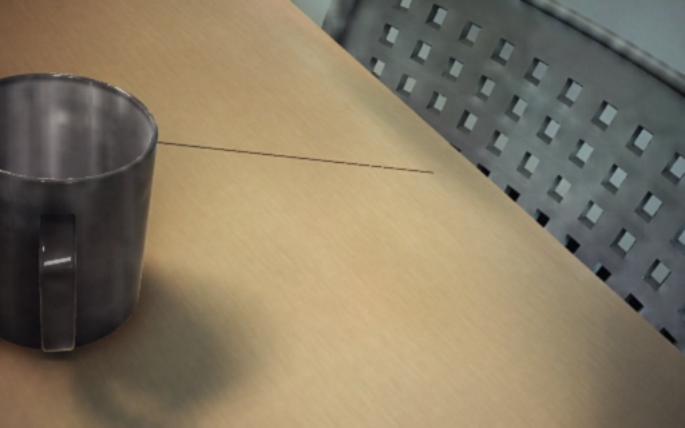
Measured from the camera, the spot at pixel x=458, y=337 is 37.7 cm away.
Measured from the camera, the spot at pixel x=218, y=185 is 42.8 cm away.
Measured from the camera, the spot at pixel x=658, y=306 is 53.7 cm away.
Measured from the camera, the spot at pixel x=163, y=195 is 40.8 cm away.
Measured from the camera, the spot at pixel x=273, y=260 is 38.9 cm away.
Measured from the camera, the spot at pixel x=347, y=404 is 32.6 cm away.
